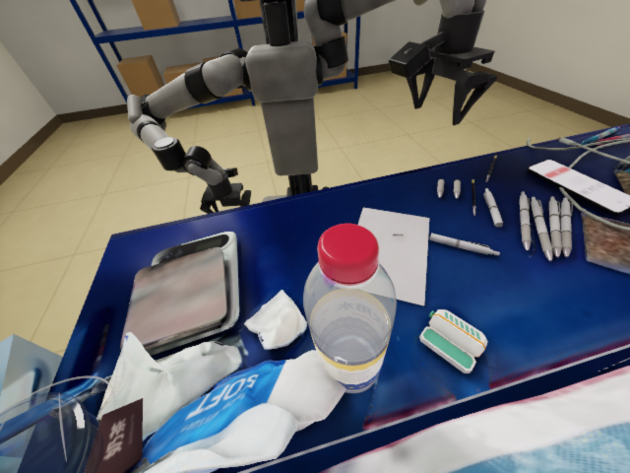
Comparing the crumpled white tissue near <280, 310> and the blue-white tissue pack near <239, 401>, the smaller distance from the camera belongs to the blue-white tissue pack.
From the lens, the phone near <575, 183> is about 47.8 cm away.
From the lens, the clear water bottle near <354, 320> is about 14.7 cm away.
